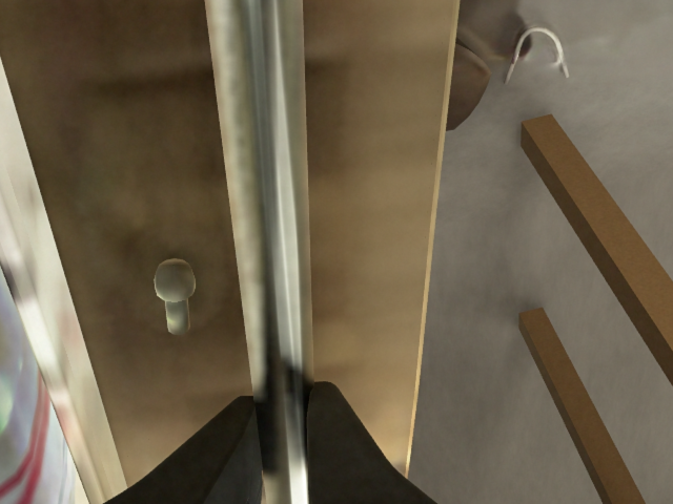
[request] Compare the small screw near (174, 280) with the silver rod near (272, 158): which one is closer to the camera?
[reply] the silver rod
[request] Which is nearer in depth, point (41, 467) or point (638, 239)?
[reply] point (41, 467)
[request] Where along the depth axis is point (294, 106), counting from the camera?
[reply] 2.5 inches
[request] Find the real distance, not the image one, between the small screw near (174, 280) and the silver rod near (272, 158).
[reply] 1.3 inches
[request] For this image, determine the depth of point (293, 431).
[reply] 3.8 inches
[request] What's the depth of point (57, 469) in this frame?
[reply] 3.7 inches
